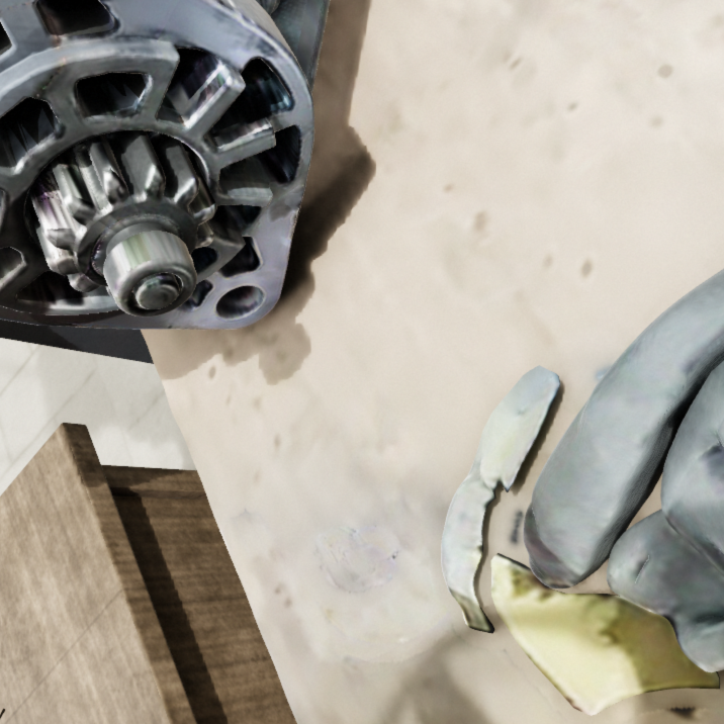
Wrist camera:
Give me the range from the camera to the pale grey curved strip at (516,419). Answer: 244 millimeters.
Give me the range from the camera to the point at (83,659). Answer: 696 millimeters.
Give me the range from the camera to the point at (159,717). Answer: 636 millimeters.
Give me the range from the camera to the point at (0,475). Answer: 1282 millimeters.
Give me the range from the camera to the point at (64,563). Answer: 728 millimeters.
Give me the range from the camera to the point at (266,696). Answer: 742 millimeters.
